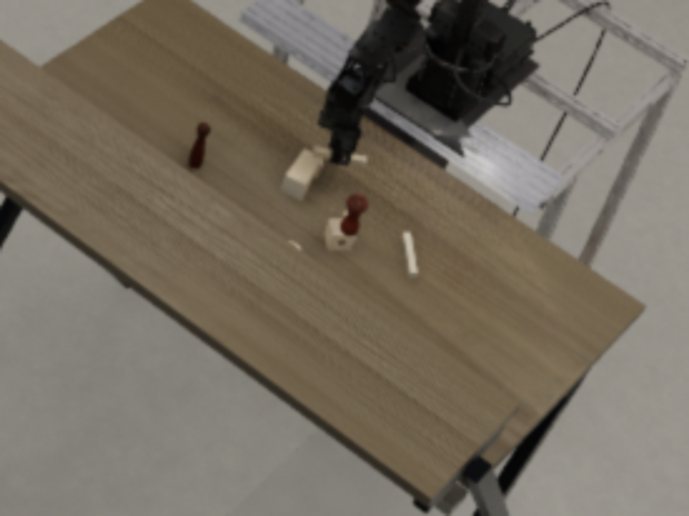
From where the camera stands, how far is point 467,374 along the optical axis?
219.6 cm

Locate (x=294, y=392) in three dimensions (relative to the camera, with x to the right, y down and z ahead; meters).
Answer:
(-0.054, 0.144, 2.120)

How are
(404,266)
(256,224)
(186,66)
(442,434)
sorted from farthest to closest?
(186,66) > (404,266) > (256,224) > (442,434)

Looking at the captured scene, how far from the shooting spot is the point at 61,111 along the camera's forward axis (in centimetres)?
232.9

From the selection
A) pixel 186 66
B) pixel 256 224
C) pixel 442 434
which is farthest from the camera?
pixel 186 66

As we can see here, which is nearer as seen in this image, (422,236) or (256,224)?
(256,224)

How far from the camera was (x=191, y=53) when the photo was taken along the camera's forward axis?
8.714 feet

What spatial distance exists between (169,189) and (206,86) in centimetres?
36.7

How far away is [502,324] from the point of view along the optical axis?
244.7 cm

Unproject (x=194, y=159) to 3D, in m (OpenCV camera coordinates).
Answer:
(-0.191, -0.126, 2.493)

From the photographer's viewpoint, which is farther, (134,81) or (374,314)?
(134,81)

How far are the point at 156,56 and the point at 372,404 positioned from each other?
28.30 inches

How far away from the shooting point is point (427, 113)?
2673 mm

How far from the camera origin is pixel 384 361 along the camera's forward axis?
2180 millimetres

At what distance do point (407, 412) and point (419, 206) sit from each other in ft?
1.57

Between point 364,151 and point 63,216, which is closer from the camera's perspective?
point 63,216

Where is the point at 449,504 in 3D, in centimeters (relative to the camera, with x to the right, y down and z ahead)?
(11.8, 27.8, 223.8)

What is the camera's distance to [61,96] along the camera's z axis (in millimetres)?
2347

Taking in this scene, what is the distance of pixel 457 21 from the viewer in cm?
261.3

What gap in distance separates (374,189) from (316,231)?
120 mm

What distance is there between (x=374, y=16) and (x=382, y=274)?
2.767 feet

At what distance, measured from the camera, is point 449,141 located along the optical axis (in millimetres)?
2646

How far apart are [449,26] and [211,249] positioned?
56.5cm
